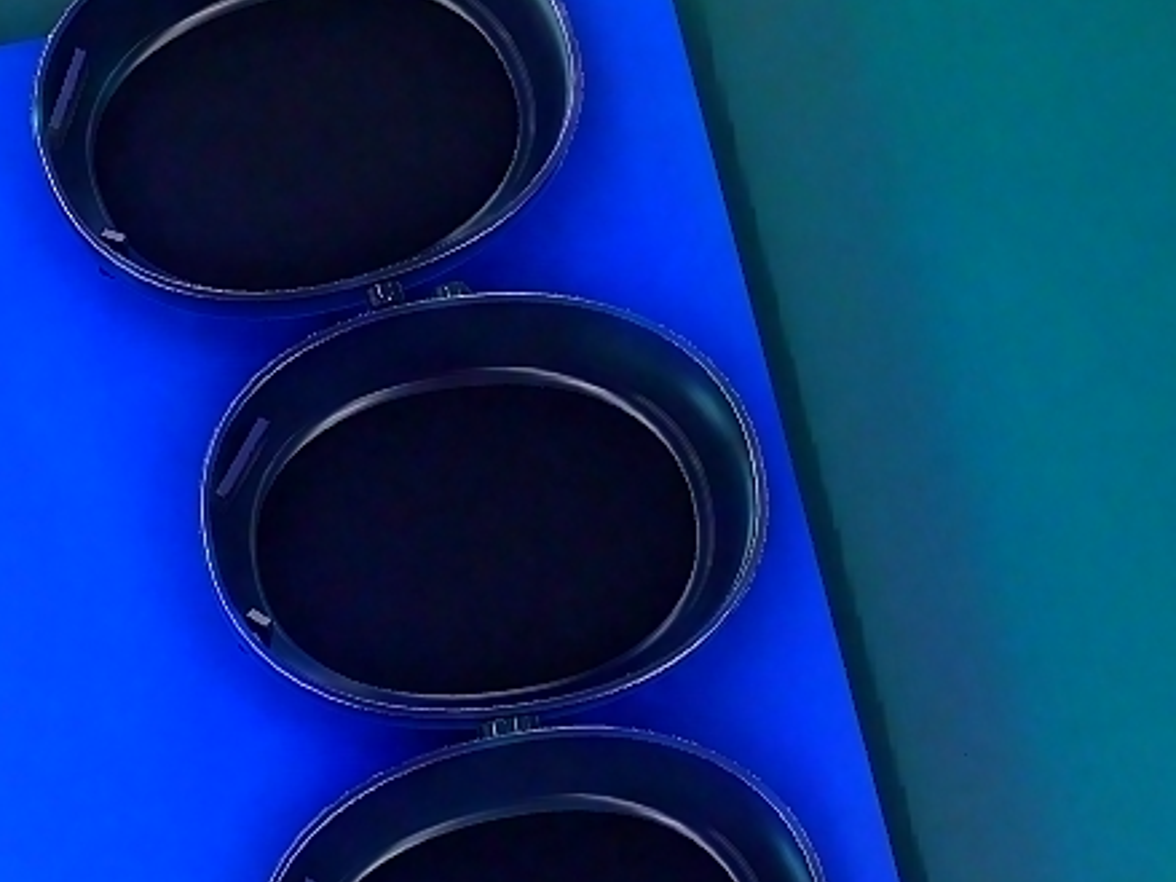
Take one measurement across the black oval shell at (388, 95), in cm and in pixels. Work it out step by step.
True span ≈ 9.7 cm
Edge pixels: (32, 125), (583, 79)
Span in the image = √((583 − 32)² + (125 − 79)²) = 553 px
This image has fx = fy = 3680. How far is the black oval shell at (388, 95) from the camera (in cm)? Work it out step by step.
Distance = focal length × true span / span in the image = 3680 × 9.7 / 553 = 64.5 cm
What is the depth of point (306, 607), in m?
0.639
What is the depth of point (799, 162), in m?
0.709
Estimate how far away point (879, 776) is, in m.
0.672
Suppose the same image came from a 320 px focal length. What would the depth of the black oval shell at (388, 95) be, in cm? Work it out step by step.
Distance = focal length × true span / span in the image = 320 × 9.7 / 553 = 5.6 cm
